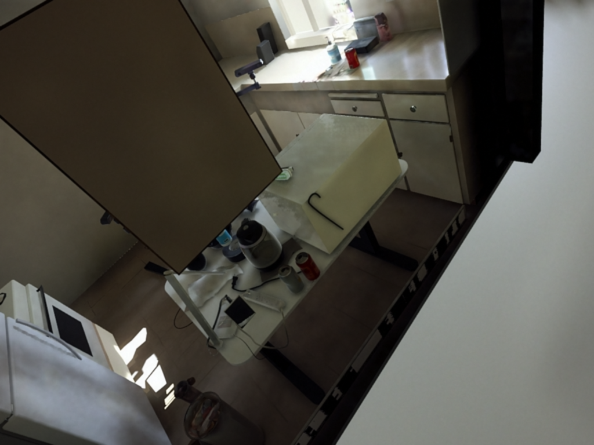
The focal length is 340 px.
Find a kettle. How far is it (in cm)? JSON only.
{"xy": [253, 240], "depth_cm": 141.9}
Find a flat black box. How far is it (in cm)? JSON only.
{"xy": [362, 47], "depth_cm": 222.8}
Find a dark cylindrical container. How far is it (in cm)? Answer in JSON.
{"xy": [187, 391], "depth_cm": 165.2}
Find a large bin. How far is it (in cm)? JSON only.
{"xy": [210, 422], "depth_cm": 149.7}
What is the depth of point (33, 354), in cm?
160.2
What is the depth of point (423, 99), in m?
1.826
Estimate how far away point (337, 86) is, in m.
2.164
